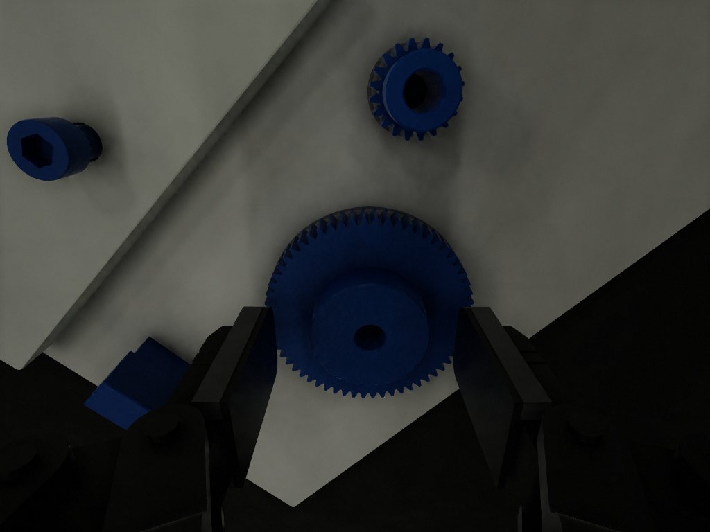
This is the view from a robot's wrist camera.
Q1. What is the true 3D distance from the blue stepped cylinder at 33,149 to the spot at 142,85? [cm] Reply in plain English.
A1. Taking depth into account, the blue stepped cylinder at 33,149 and the spot at 142,85 are 2.6 cm apart.

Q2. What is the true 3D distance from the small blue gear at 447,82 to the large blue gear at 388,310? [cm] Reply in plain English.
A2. Taking depth into account, the small blue gear at 447,82 and the large blue gear at 388,310 are 5.6 cm apart.

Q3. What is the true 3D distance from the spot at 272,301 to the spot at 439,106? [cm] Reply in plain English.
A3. Taking depth into account, the spot at 272,301 and the spot at 439,106 are 6.9 cm apart.

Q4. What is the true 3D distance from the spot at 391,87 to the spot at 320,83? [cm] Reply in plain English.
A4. Taking depth into account, the spot at 391,87 and the spot at 320,83 are 2.8 cm apart.

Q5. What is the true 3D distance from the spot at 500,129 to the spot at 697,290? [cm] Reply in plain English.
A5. Taking depth into account, the spot at 500,129 and the spot at 697,290 are 9.2 cm apart.

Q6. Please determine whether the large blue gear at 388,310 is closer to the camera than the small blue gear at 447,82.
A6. no

